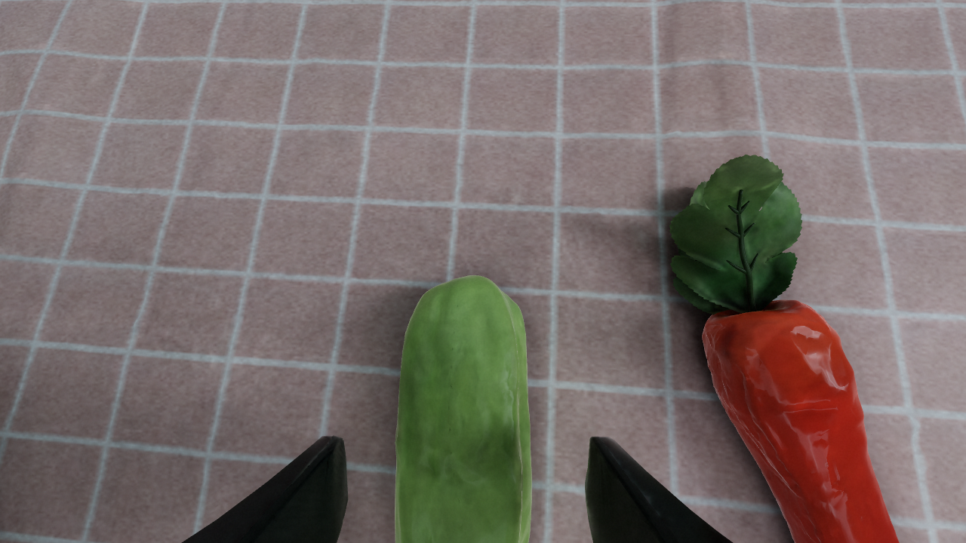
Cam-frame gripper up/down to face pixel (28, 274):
Up
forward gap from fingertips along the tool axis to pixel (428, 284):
0.07m
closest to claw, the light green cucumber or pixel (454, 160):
The light green cucumber
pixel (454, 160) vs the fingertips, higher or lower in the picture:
Higher
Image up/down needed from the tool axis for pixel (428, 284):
Up
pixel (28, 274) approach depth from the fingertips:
0.08m
